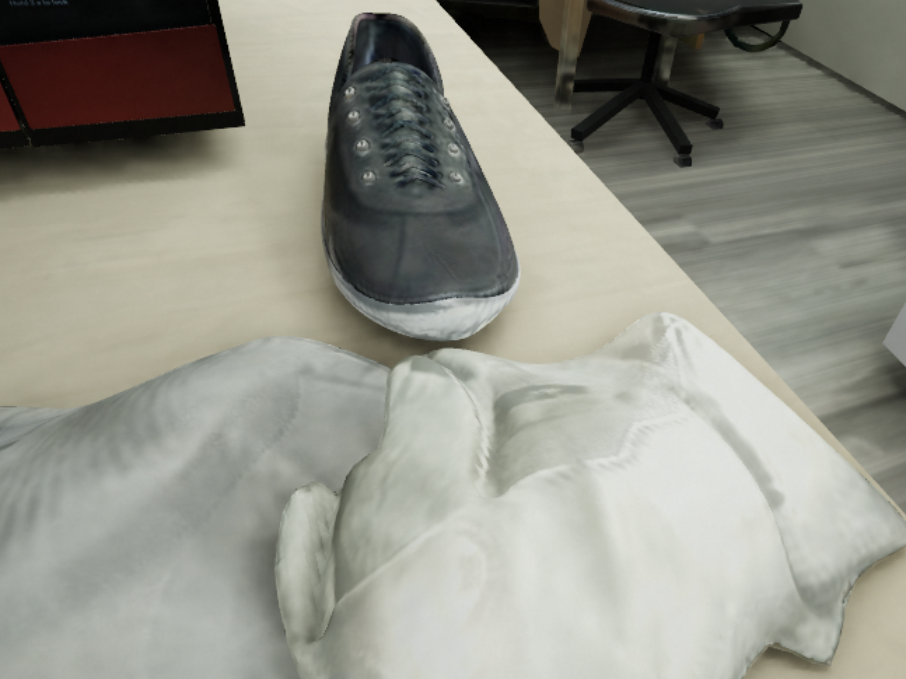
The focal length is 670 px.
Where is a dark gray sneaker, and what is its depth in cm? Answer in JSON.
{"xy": [380, 241], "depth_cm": 27.7}
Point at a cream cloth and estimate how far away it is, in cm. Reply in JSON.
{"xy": [497, 542], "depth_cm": 14.6}
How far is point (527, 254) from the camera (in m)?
0.355
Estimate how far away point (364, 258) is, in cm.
27.4
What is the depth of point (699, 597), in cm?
17.8
